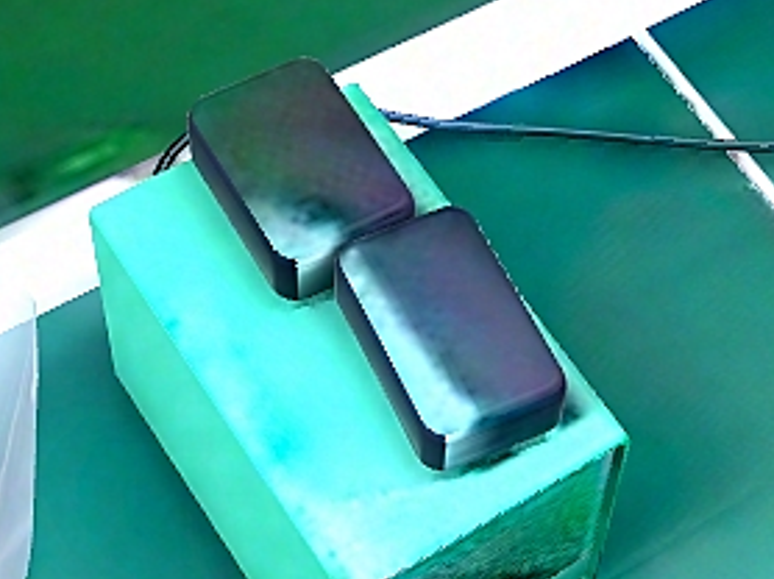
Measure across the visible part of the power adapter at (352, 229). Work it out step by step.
Actual size: about 12.4 cm
Edges: (228, 86), (531, 436)
Apparent size = sqrt((531 - 228)^2 + (436 - 86)^2) = 463 px
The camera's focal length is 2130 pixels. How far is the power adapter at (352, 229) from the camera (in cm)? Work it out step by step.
Depth = focal length * actual size / apparent size = 2130 * 12.4 / 463 = 57.0 cm
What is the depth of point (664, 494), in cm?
63.9
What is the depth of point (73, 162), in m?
0.69
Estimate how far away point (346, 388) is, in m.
0.54
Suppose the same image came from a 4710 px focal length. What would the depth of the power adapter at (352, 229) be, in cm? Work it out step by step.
Depth = focal length * actual size / apparent size = 4710 * 12.4 / 463 = 126.1 cm
